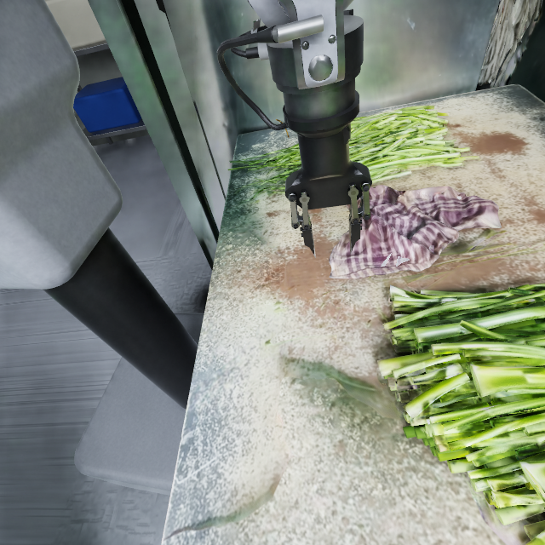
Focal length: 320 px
What's the z-distance of the purple plaid cloth seen at 416,220 from the camera?
approx. 47.1 cm
Tell me the distance from the viewpoint to the green stalk seen at 446,349.
approx. 28.7 cm
farther from camera: pixel 272,333 or pixel 139,290?
pixel 139,290
Tell me the distance between the camera and pixel 230,537.
approx. 27.6 cm
Looking at this photo, what's the depth of pixel 490,482?
approx. 24.7 cm
Taking depth into account, what's the distance between the purple plaid cloth seen at 416,220 and pixel 224,225?
approx. 31.5 cm
